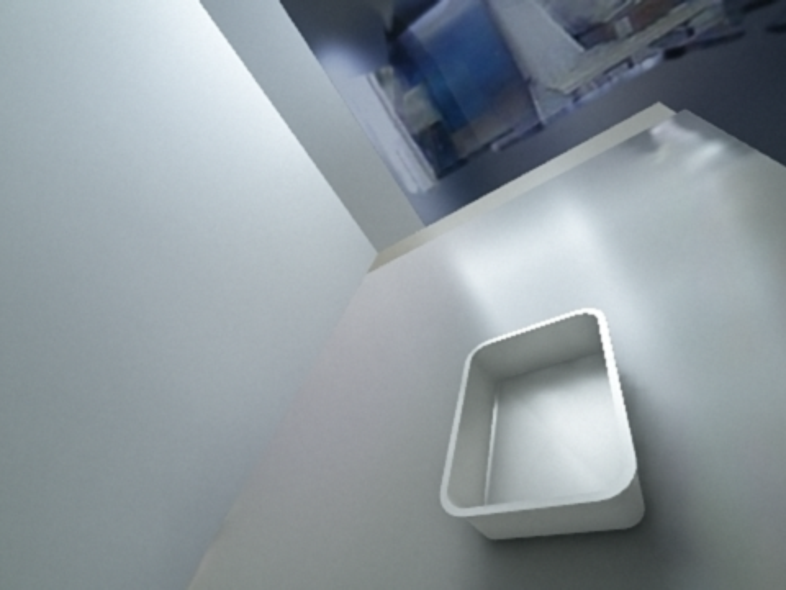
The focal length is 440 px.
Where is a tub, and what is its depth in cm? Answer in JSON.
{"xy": [565, 418], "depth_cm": 36.6}
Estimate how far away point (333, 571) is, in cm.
38.5
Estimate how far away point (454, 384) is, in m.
0.50
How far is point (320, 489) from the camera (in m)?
0.49
